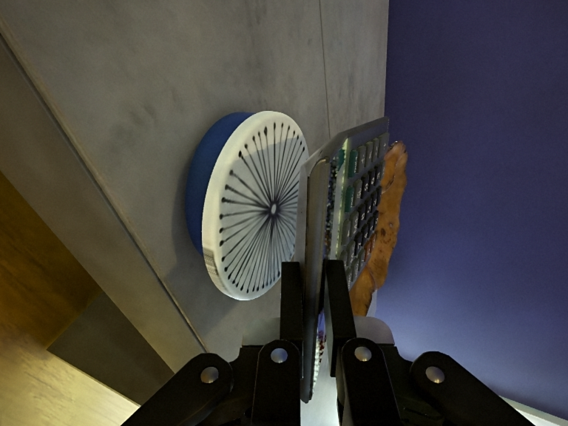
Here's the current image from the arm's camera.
<question>I want to know how far the spot at pixel (385,371) is from the camera. Reply in plain English.</question>
<answer>9.0 cm or so.</answer>
<question>How far is the spot at pixel (86,142) from where the picture was taken? Reply in plain English.</question>
<answer>Roughly 12.4 cm from the viewpoint.</answer>
<question>Tell me whether the spot at pixel (297,47) is closer to the camera than the spot at pixel (436,217). True or false?</question>
<answer>true</answer>
<question>Of the spot at pixel (208,279) and the spot at pixel (306,34), which is a longer way from the camera? Reply in plain English.</question>
<answer>I'd go with the spot at pixel (306,34).</answer>
